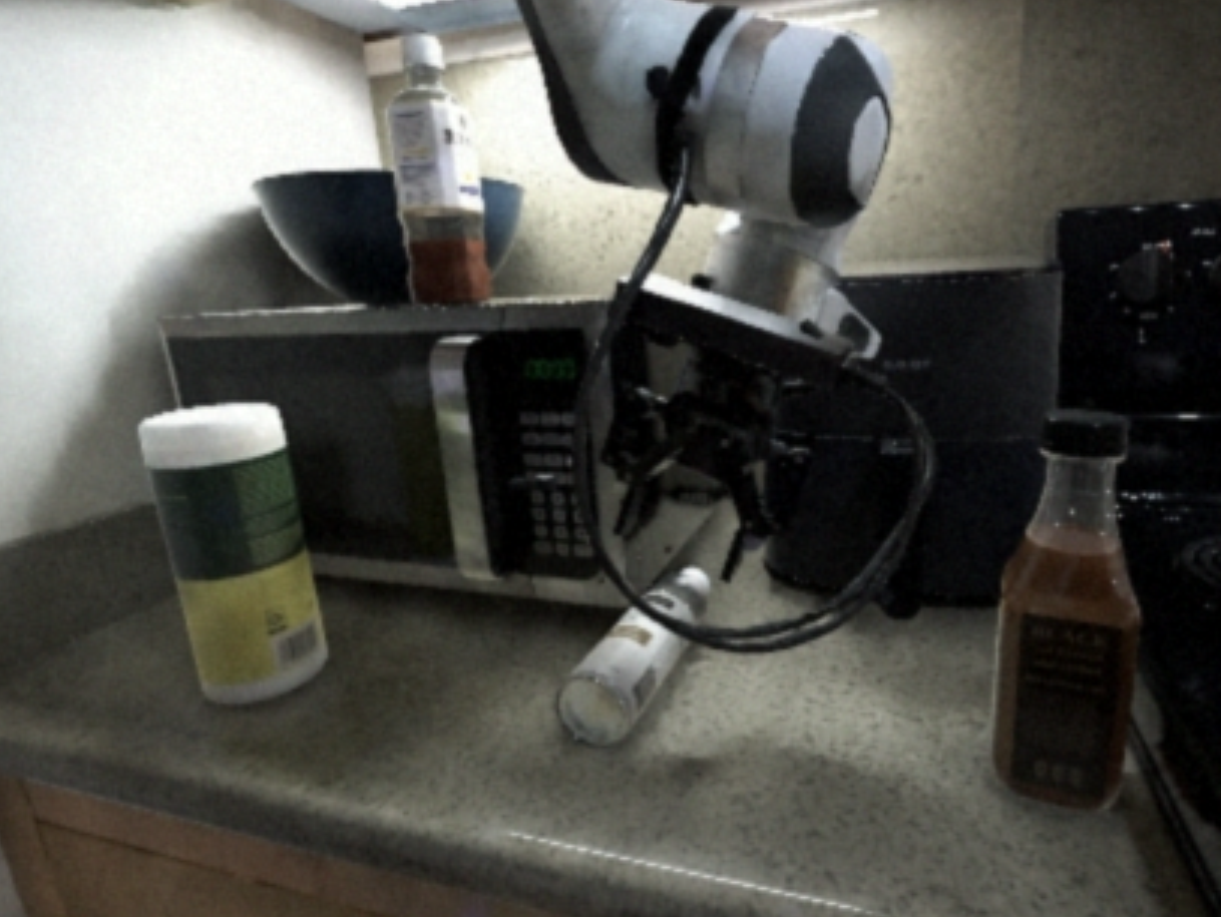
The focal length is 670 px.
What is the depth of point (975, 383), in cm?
53.6
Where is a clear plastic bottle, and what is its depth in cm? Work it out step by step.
Location: (452, 220)
Opposite edges: (421, 63), (452, 303)
Span in pixels = sqrt((452 - 421)**2 + (303 - 63)**2) = 242 px
True span ~ 19.5 cm
Depth = focal length * true span / span in pixels = 670 * 19.5 / 242 = 54.0 cm
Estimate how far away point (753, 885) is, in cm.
33.5
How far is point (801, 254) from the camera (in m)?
0.413
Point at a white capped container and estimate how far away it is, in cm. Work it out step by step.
Location: (230, 536)
Opposite edges: (218, 466), (265, 700)
Span in pixels = sqrt((265 - 218)**2 + (700 - 466)**2) = 239 px
True span ~ 17.9 cm
Depth = focal length * true span / span in pixels = 670 * 17.9 / 239 = 50.2 cm
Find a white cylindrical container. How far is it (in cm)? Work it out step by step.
Location: (590, 690)
Opposite edges: (586, 658), (649, 702)
Span in pixels = sqrt((649 - 586)**2 + (702 - 658)**2) = 77 px
True span ~ 5.2 cm
Depth = focal length * true span / span in pixels = 670 * 5.2 / 77 = 45.2 cm
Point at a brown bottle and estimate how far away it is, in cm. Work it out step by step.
Location: (1072, 711)
Opposite edges: (1051, 805), (1085, 460)
Span in pixels = sqrt((1085 - 1051)**2 + (805 - 460)**2) = 347 px
True span ~ 19.3 cm
Depth = focal length * true span / span in pixels = 670 * 19.3 / 347 = 37.3 cm
